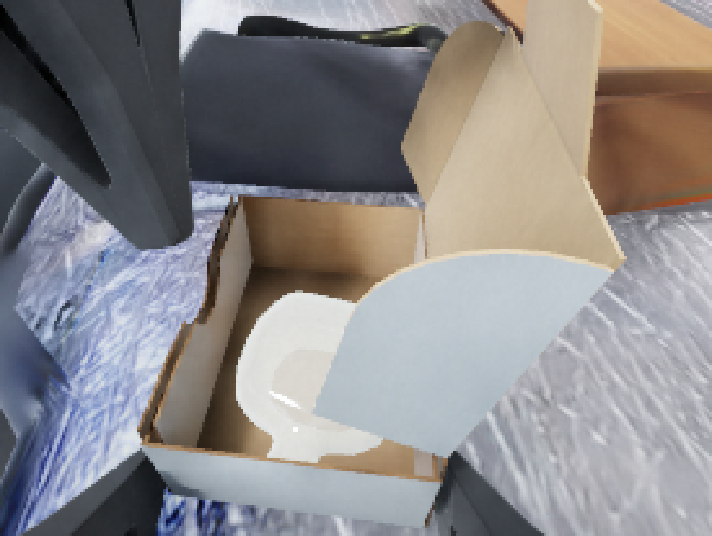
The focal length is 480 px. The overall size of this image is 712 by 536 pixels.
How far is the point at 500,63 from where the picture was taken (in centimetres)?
9.4

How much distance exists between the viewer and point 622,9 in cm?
18.2

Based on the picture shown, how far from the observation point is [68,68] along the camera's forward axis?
0.062 m

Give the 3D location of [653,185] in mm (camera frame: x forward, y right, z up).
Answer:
(180, 110, 35)

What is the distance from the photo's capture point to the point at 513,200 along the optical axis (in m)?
0.081

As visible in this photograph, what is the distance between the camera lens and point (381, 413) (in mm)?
89

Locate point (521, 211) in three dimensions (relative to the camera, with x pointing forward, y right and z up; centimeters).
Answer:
(7.8, 2.7, 1.1)

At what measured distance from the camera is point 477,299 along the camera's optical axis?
63 millimetres

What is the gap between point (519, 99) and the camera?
8.4cm

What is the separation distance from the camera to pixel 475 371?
0.246ft

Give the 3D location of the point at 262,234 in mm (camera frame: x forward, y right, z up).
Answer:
(152, -29, 14)

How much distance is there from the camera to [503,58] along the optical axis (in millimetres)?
93
